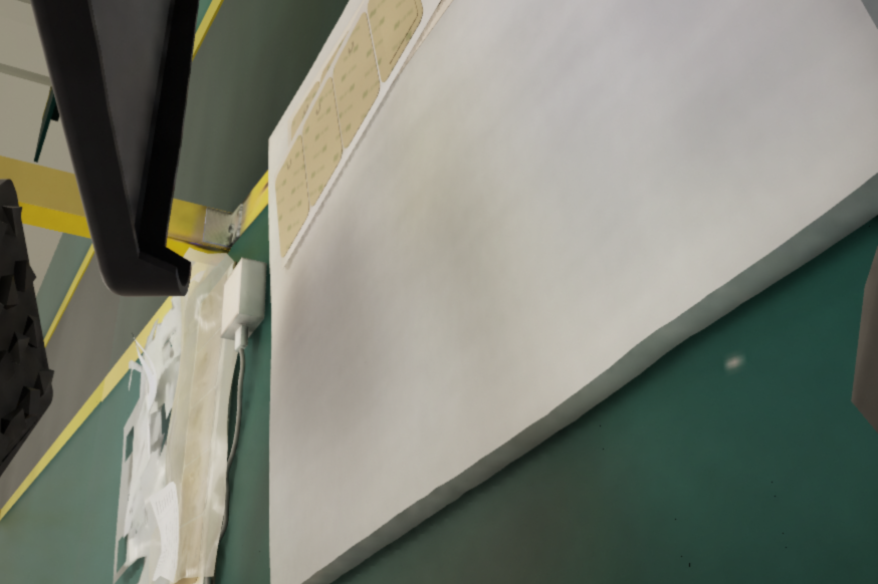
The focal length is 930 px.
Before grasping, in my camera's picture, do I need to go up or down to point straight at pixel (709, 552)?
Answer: Down
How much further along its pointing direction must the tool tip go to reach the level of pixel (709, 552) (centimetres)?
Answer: About 14.5 cm
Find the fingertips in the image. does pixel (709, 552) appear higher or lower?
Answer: Lower
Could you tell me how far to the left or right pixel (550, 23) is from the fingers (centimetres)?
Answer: Right by 5.4 cm
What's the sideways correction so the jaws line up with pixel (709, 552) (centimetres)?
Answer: Right by 9.0 cm
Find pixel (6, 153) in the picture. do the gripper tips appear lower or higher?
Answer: Lower
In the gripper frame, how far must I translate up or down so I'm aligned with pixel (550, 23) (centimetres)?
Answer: Down by 1.9 cm
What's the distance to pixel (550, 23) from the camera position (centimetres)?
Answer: About 39.1 cm
